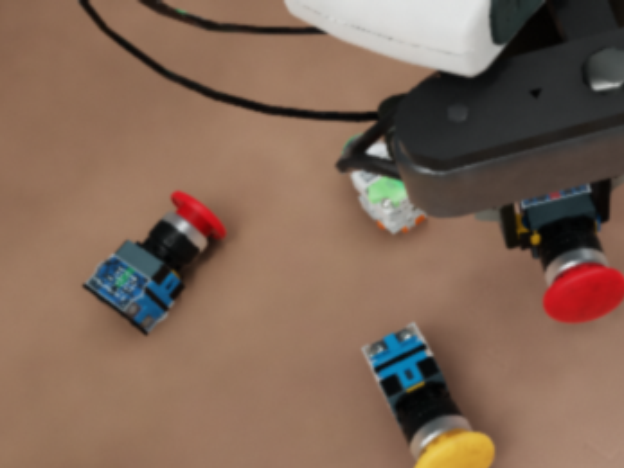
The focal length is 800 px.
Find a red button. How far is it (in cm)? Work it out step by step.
Location: (135, 267)
Opposite edges: (115, 313), (198, 201)
Apparent span = √((198 - 115)² + (313 - 201)²) = 139 px
Real span ≈ 7.7 cm
Depth = focal length × real span / apparent span = 800 × 7.7 / 139 = 44.3 cm
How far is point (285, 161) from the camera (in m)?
0.513
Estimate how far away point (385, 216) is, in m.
0.456
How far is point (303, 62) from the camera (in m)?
0.558
